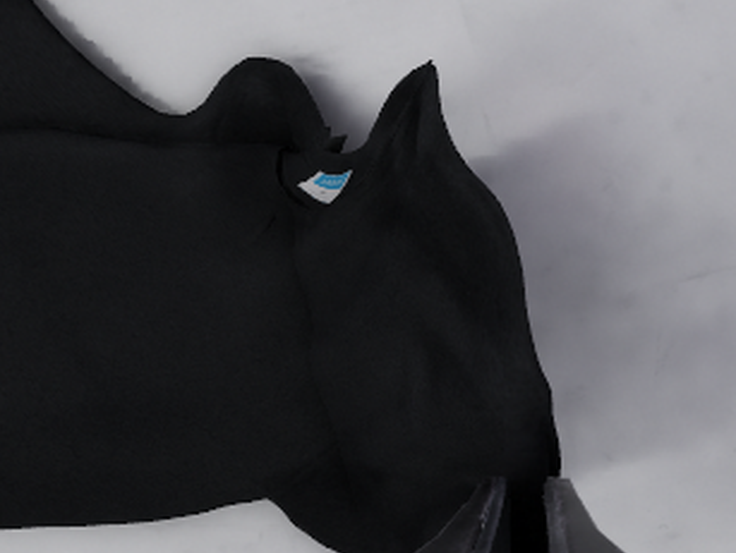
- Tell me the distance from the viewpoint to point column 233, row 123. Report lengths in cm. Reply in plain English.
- Relative to the camera, point column 233, row 123 sits at a depth of 27.7cm.
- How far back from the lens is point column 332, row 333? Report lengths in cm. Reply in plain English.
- From the lens, point column 332, row 333 is about 24.5cm away.
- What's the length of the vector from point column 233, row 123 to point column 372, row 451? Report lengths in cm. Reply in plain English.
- The Euclidean distance from point column 233, row 123 to point column 372, row 451 measures 12.5cm.
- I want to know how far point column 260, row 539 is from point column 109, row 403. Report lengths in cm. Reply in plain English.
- The estimated distance from point column 109, row 403 to point column 260, row 539 is 8.0cm.
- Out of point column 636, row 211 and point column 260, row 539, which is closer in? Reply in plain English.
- Comparing how far point column 636, row 211 and point column 260, row 539 are from the camera, the nearer is point column 636, row 211.
